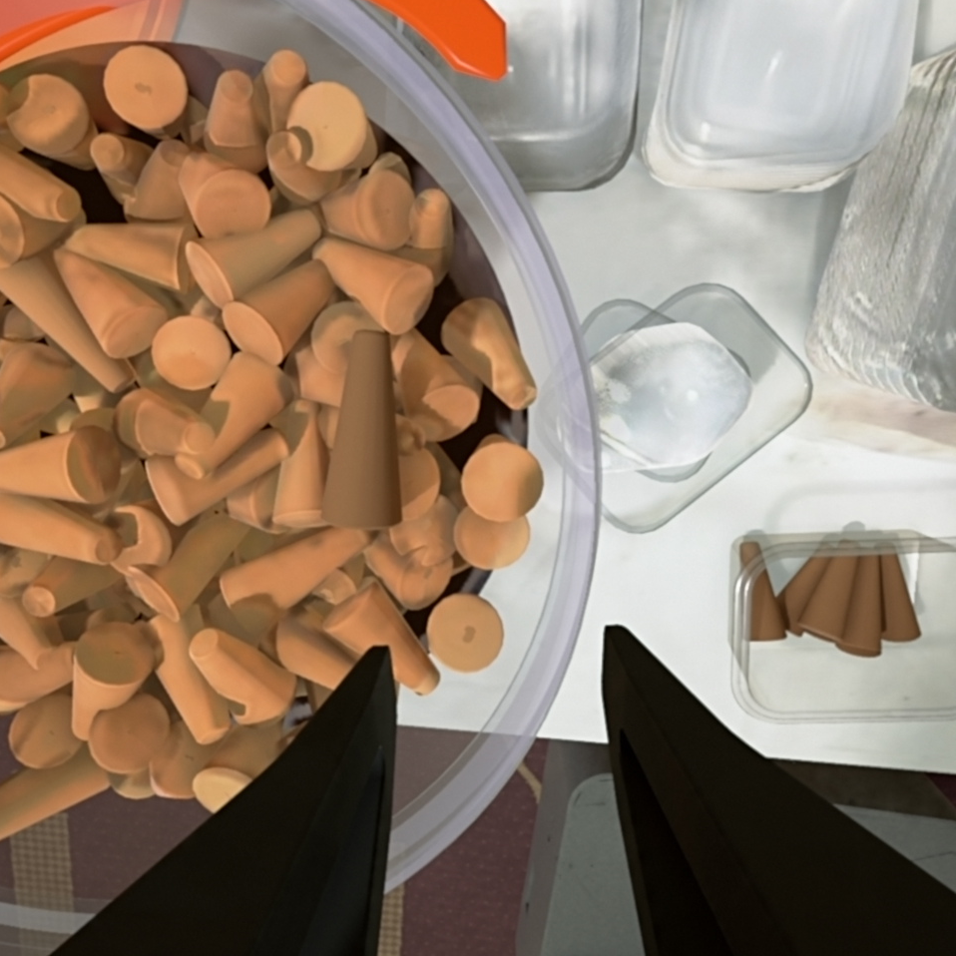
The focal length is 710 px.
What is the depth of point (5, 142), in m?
0.169
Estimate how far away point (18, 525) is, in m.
0.161
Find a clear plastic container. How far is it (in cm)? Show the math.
Pixel: (717, 381)
Edges: (620, 334), (730, 473)
Size in the image = sqrt((730 - 620)**2 + (473 - 334)**2) = 177 px
Actual size ~ 6.4 cm
Depth = focal length * actual size / size in the image = 710 * 6.4 / 177 = 25.7 cm
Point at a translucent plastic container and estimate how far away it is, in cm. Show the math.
Pixel: (763, 4)
Edges: (665, 42), (913, 42)
Size in the image = 913 - 665 = 248 px
Actual size ~ 7.4 cm
Depth = focal length * actual size / size in the image = 710 * 7.4 / 248 = 21.2 cm
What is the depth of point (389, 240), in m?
0.161
